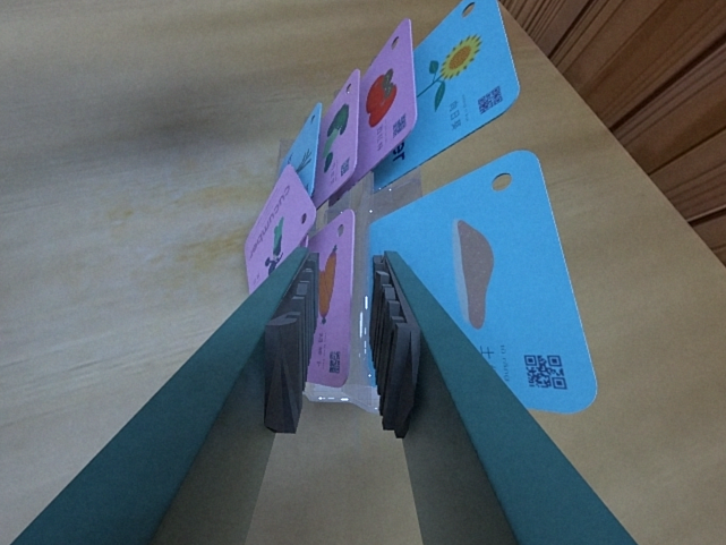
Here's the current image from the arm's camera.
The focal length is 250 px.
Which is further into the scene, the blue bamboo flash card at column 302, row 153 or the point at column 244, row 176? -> The point at column 244, row 176.
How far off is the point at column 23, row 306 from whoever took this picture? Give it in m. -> About 0.173 meters.
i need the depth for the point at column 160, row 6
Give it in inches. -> About 11.6 inches.
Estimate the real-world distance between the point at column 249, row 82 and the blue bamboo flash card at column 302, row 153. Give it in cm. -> About 17.5 centimeters.
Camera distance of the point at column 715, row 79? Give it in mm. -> About 237 millimeters.
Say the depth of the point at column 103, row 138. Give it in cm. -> About 22.6 centimeters.
